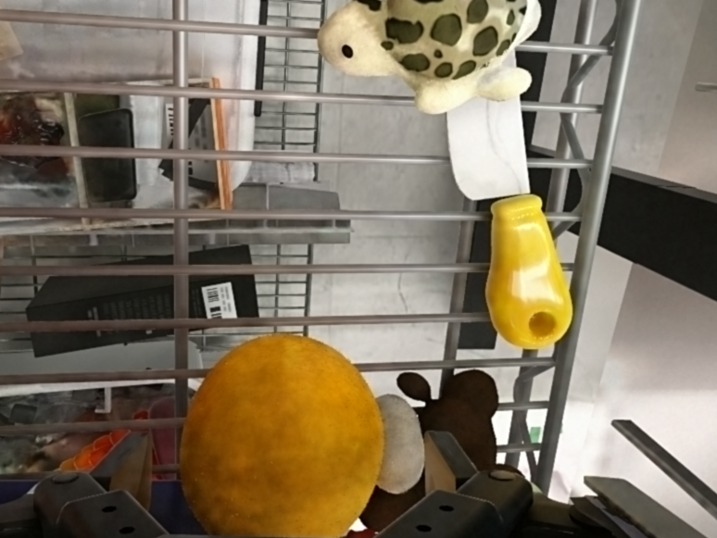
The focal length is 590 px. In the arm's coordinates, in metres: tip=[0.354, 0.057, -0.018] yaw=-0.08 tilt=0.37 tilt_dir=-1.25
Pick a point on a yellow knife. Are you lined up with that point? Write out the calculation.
Yellow knife: pixel (511, 294)
Going straight down, the gripper lands at: (276, 382)
Gap right in the image ≈ 0.080 m
Gap up in the image ≈ 0.037 m
Image right, in the arm's axes = (cos(yaw), sin(yaw)) = (cos(-0.08), sin(-0.08)) = (0.997, -0.080)
Image up, in the arm's axes = (-sin(yaw), cos(yaw)) = (0.080, 0.997)
Move = gap right × image right + gap up × image up = 0.080 × (0.997, -0.080) + 0.037 × (0.080, 0.997) = (0.083, 0.030) m
New position = tip + move = (0.354, 0.057) + (0.083, 0.030) = (0.437, 0.087) m
Length of the move = √(0.083² + 0.030²) = 0.088 m
Lined up (within 0.02 m)? 0.088 ≥ 0.02, so no
